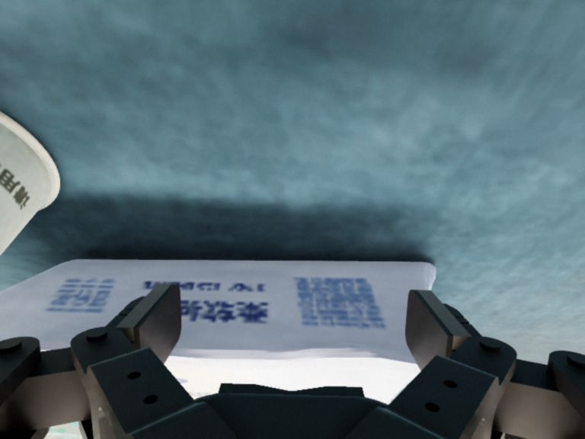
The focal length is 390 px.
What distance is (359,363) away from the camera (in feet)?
0.513

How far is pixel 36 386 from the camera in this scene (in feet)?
0.299

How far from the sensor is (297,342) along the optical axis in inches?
6.29

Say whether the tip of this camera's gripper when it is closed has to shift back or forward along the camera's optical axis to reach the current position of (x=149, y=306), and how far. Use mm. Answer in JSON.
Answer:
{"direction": "back", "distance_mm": 30}

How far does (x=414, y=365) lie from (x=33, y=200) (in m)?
0.171

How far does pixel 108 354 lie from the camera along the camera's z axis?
0.091 m

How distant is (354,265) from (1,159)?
0.536ft

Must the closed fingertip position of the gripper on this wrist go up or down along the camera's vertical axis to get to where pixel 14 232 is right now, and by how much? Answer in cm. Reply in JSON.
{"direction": "up", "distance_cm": 2.8}

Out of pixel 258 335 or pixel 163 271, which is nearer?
pixel 258 335

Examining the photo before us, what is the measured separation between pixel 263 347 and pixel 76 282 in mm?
105

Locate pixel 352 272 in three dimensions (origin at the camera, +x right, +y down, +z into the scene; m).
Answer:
(0.032, 0.028, 0.206)

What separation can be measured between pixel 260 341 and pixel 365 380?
0.052 m

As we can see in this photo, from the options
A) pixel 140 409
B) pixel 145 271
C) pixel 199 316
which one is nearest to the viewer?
pixel 140 409

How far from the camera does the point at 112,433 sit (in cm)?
7.9

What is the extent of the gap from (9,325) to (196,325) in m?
0.077

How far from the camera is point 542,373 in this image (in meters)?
0.096

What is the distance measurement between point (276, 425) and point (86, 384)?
0.044 m

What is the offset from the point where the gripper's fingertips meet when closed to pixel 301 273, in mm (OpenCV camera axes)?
(4, -4, 54)

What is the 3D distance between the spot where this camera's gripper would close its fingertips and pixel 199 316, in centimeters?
5.1

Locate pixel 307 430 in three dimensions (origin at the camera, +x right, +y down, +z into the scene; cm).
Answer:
(0.3, 3.8, 7.0)

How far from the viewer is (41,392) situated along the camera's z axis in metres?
0.092

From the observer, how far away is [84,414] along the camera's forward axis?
96mm

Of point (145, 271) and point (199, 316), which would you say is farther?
point (145, 271)

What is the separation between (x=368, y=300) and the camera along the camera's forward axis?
18.9cm

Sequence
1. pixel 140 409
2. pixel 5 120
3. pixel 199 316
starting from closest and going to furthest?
pixel 140 409, pixel 5 120, pixel 199 316

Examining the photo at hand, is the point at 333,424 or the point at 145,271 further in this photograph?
the point at 145,271

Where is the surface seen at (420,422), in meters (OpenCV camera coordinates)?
(0.021, 0.034, 0.064)
